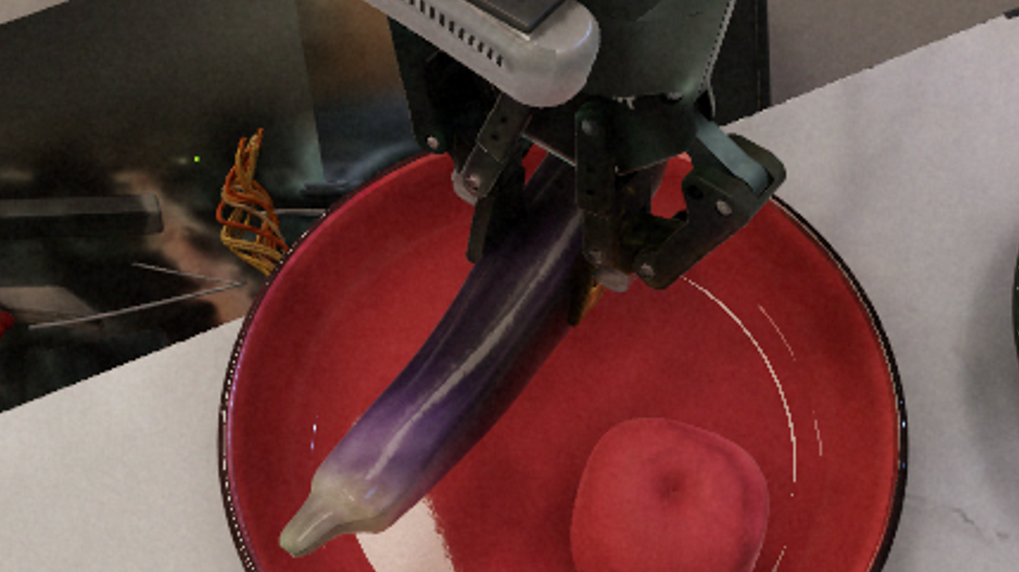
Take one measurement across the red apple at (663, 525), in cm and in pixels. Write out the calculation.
True size ≈ 6.4 cm
Edges: (577, 497), (757, 557)
Size in the image = √((757 - 577)² + (557 - 497)²) = 190 px
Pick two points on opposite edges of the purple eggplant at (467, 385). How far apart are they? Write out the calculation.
True size ≈ 3.6 cm
Edges: (418, 350), (504, 412)
Size in the image = √((504 - 418)² + (412 - 350)²) = 106 px
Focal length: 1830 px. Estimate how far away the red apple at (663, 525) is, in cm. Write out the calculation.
Distance = focal length · true size / size in the image = 1830 · 6.4 / 190 = 61.6 cm
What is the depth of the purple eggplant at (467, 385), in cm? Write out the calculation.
Distance = focal length · true size / size in the image = 1830 · 3.6 / 106 = 62.2 cm
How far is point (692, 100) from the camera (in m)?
0.549
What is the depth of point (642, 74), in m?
0.526
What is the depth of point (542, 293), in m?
0.613
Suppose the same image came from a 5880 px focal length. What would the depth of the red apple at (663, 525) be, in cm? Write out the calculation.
Distance = focal length · true size / size in the image = 5880 · 6.4 / 190 = 198.1 cm
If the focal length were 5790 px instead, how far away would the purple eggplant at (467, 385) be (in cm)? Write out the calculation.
Distance = focal length · true size / size in the image = 5790 · 3.6 / 106 = 196.6 cm
